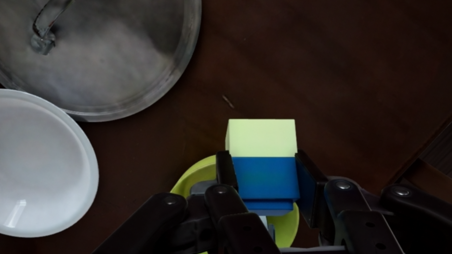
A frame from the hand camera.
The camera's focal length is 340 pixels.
* **TCP lateral offset to the white bowl at pixel <35, 169>:** Left: 182 mm.
* **Up/down to aim the gripper at the white bowl at pixel <35, 169> (camera frame):** Down.
